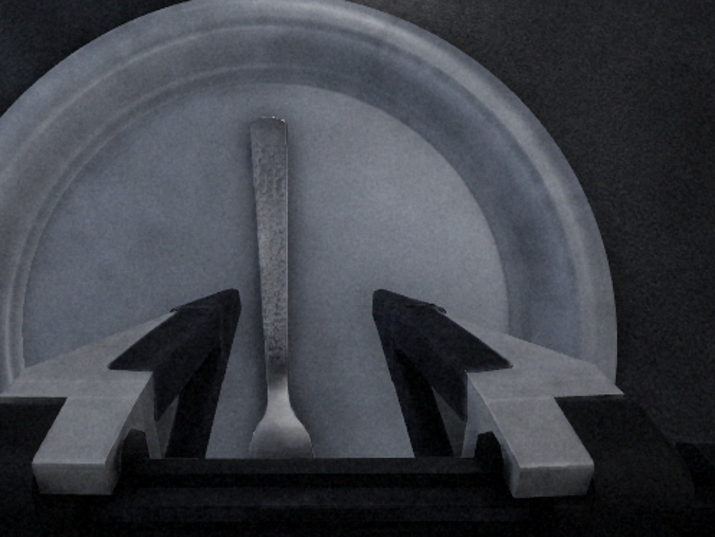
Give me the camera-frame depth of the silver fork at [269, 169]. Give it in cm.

About 20.2 centimetres

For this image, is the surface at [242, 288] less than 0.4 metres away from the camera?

Yes

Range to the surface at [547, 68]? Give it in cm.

About 23.1 centimetres

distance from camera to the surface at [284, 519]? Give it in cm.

About 7.9 centimetres

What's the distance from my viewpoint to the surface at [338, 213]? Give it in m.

About 0.207 metres

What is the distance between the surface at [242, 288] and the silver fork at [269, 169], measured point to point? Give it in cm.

About 5.1 centimetres

